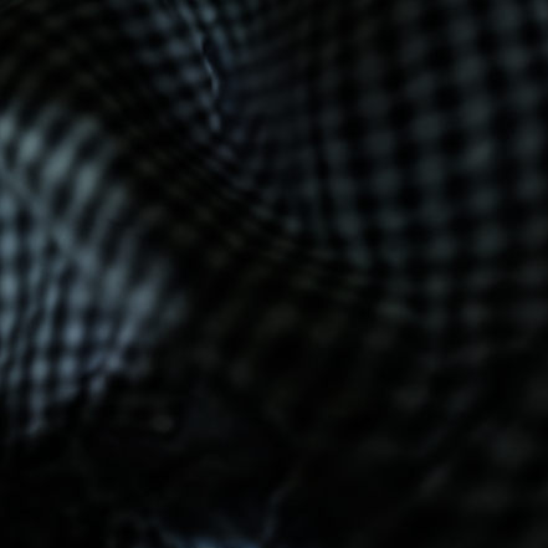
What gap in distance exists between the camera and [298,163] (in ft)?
0.42

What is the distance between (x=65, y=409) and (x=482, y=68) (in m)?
0.10

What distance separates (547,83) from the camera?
107mm

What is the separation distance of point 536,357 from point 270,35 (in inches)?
2.85

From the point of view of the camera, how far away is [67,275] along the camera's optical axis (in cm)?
14.4

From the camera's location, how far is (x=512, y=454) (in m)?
0.10

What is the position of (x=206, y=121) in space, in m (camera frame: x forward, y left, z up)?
(0.135, 0.012, 0.026)

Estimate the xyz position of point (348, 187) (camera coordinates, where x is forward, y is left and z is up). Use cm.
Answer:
(12.2, -1.1, 1.3)

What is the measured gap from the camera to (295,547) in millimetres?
144

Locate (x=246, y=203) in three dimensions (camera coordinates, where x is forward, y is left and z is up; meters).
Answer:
(0.124, 0.004, 0.011)

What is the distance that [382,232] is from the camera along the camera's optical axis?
0.12 m

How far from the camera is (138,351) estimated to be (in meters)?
0.14

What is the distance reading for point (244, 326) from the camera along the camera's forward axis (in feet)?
0.40

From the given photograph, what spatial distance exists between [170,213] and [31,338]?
0.152 feet

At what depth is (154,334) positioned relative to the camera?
0.14 m
